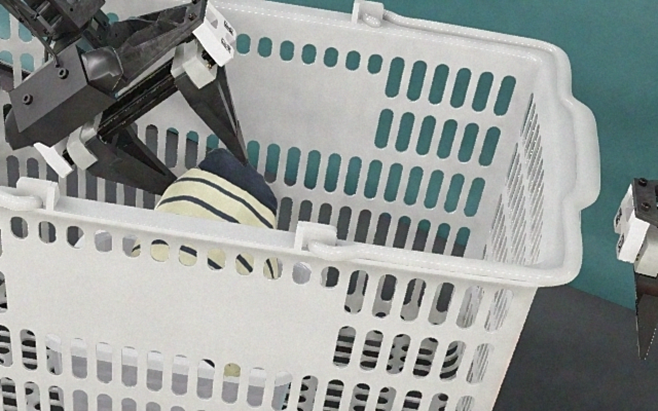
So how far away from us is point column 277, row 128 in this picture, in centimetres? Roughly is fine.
117 centimetres
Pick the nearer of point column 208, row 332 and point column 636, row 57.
point column 208, row 332
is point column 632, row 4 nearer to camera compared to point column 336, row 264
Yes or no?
no
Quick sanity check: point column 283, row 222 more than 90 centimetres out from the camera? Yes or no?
yes
